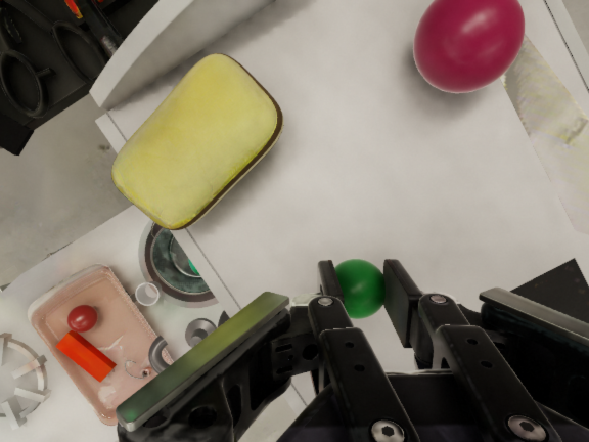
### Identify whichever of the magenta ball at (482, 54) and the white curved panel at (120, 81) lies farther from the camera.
the white curved panel

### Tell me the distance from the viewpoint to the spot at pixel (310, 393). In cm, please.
22.5 cm

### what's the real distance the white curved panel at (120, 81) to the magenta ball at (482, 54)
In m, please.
0.175 m

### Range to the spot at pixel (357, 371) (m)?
0.083 m

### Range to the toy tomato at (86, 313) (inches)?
21.0 in

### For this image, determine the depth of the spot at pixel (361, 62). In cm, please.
20.8 cm

